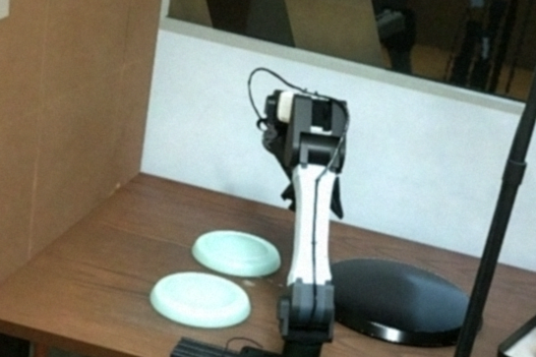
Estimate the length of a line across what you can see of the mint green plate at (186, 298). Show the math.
Real size ≈ 18.0 cm
Endpoints: (150, 293), (249, 307)
Size in the image = √((249 - 150)² + (307 - 293)²) = 100 px
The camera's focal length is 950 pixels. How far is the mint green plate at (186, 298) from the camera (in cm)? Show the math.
Distance from the camera = focal length × real size / size in the image = 950 × 18.0 / 100 = 171.0 cm
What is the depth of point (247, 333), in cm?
168.8
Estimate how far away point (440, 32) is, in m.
2.134
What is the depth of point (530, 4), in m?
2.084
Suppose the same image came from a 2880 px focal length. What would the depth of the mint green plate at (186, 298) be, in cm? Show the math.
Distance from the camera = focal length × real size / size in the image = 2880 × 18.0 / 100 = 518.4 cm
